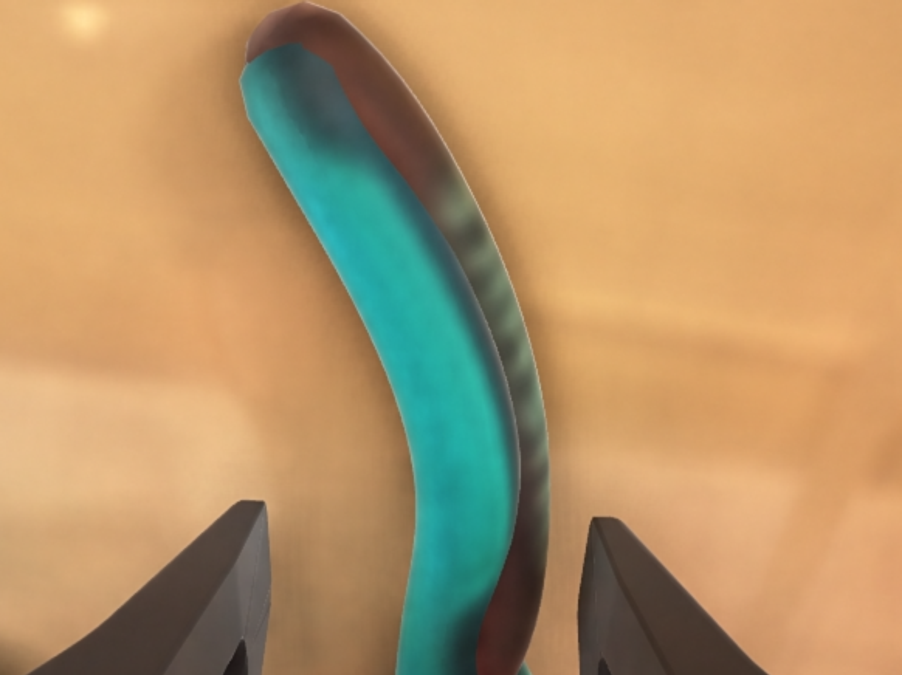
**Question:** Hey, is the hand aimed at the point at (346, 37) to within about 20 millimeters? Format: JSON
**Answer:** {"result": false}

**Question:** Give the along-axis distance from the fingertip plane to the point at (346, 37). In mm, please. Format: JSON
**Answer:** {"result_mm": 6}

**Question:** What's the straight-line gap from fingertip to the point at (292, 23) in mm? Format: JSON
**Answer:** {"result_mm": 57}

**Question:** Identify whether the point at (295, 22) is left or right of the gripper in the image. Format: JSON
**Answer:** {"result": "left"}

